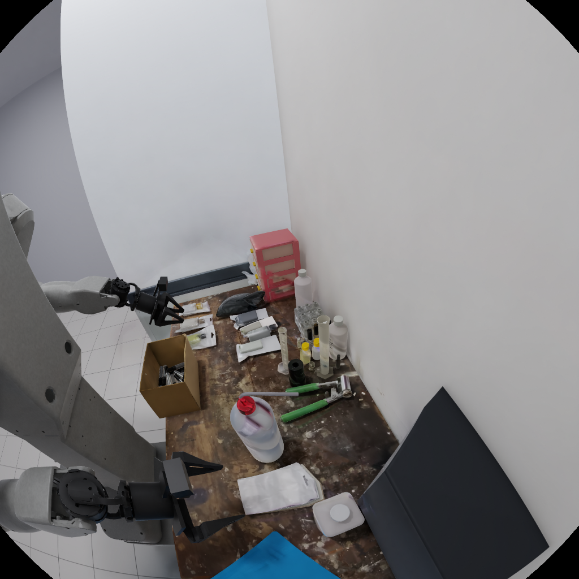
Tell me how far it is between the dark grey box near 413,518 and the black pouch near 245,301.
Options: 226.2cm | 81.6cm | 49.0cm | 135.9cm
81.6cm
Tell me how far it is between the surface at 338,324 and the large translucent plastic bottle near 268,439.
Options: 34.3cm | 17.6cm
34.3cm
Tell me how far it is between the bagged yellow bottle near 199,342 and the surface at 74,392.
Options: 79.0cm | 136.8cm | 45.6cm | 26.3cm
45.6cm
